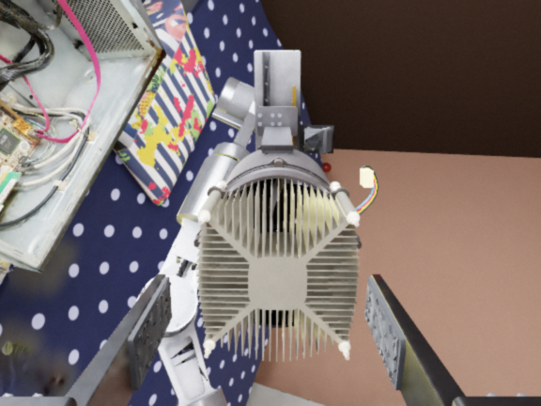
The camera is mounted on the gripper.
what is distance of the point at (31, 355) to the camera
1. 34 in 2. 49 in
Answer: 1.
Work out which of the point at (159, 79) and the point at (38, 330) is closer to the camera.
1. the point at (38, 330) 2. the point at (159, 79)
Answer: 1.
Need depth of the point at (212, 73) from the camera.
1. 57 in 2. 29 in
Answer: 1.
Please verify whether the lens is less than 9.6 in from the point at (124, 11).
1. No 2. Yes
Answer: 1.
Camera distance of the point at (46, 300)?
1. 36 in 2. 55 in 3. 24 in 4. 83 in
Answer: 1.
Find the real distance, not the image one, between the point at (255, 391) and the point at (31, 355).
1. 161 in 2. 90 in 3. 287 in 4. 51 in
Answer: 4.
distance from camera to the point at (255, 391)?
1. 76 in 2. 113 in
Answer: 1.
